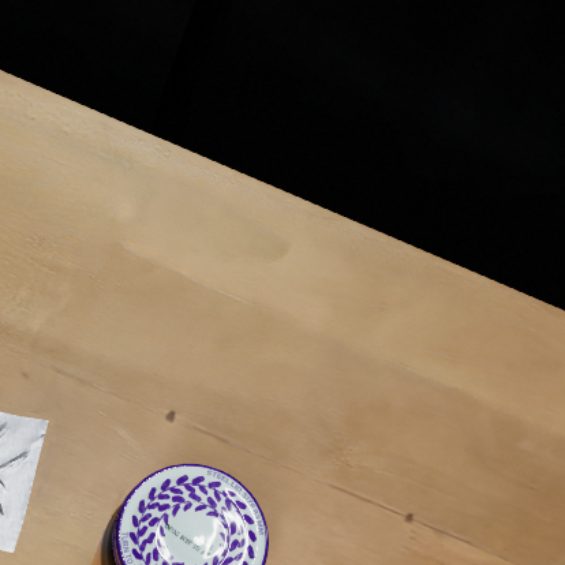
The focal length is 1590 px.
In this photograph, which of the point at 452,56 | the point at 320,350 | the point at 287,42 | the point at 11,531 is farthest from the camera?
the point at 287,42

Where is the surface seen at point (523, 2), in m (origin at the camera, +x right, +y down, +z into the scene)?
(0.164, -0.190, 1.100)

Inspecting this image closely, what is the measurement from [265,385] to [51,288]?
12.4cm

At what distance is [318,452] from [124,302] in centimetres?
12.9

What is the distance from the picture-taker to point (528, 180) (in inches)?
49.80

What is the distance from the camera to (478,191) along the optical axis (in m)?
1.300

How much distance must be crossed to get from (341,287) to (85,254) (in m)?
0.141

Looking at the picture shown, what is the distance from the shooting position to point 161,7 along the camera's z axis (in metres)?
1.152

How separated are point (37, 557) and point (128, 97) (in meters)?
0.569

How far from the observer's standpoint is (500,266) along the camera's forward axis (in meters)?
1.398

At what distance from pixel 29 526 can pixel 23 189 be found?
0.187 m

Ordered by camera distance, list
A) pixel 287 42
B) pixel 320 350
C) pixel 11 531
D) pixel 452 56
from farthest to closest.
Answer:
pixel 287 42 > pixel 452 56 > pixel 320 350 > pixel 11 531

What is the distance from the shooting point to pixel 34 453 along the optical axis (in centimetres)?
79.4

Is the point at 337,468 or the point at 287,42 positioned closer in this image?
the point at 337,468

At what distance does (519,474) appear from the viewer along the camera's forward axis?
0.844m

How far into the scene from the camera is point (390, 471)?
829 mm

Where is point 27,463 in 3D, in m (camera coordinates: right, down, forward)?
(-0.128, 0.091, 0.791)

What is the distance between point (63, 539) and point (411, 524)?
180 millimetres

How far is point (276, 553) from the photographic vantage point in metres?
0.798

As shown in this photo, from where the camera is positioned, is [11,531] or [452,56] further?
[452,56]

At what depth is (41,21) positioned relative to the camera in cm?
125.5

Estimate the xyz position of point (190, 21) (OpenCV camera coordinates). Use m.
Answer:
(-0.078, -0.220, 1.348)
